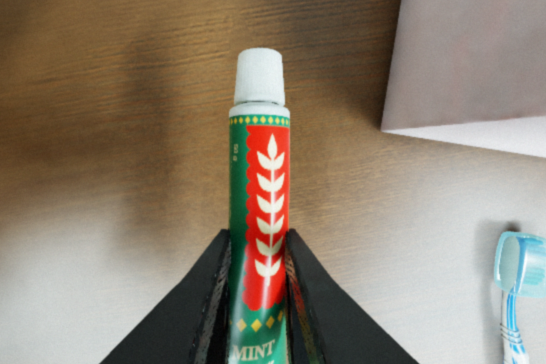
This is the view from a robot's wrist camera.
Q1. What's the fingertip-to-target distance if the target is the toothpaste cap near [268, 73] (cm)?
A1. 6.0 centimeters

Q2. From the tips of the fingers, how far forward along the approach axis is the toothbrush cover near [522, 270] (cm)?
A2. 2.8 centimeters

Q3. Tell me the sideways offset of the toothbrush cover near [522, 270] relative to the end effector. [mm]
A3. Right 152 millimeters

